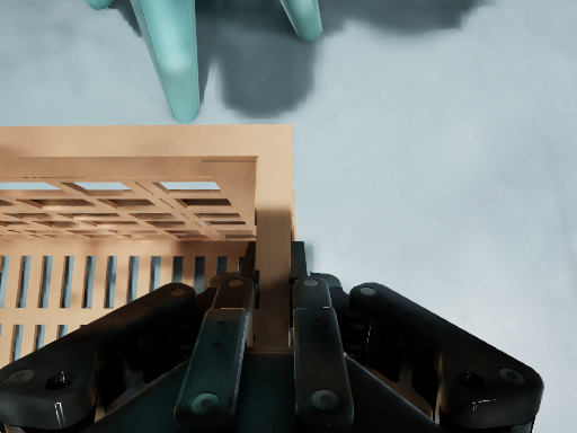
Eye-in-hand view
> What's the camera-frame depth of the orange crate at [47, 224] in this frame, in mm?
340 mm
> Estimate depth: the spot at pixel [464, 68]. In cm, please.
50.4 cm
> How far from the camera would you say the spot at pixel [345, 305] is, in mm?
136 mm
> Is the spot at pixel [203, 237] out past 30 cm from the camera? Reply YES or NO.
YES
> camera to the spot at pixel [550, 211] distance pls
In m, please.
0.473 m
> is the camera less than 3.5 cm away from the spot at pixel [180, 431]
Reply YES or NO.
NO
